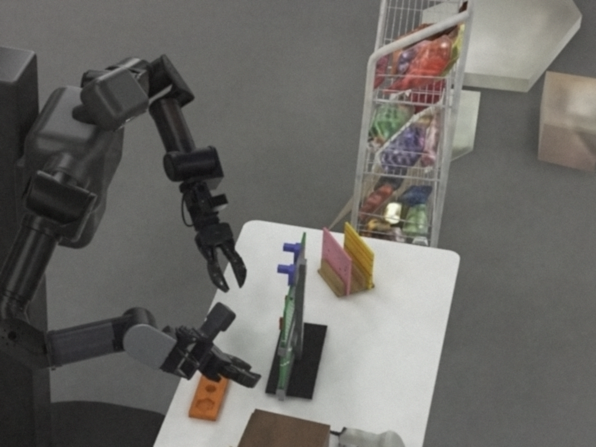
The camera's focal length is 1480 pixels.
How far from the camera would you say the spot at pixel 45,211 is? Use cm. Round it. Spell it out.
=> Three hundred nine centimetres
Who's closer to the camera, the spot at pixel 467,408 or the slab rack @ 324,269?
=> The slab rack @ 324,269
In this picture, how far from the camera is the pink slab @ 332,245? Use cm. Round it. Spell it out.
=> Three hundred eighty-five centimetres
For this image, determine the depth of the wire rack @ 404,42. Use cm. Round it. Spell it out.
=> Four hundred eighteen centimetres
Next, the distance between the slab rack @ 324,269 and the pink slab @ 332,245. Use cm. Round it. Spell it out.
=> Nine centimetres
Tell me the distance from the viewpoint to the spot at pixel 285,338. Use cm. Round it. Spell it out.
=> Three hundred forty-two centimetres
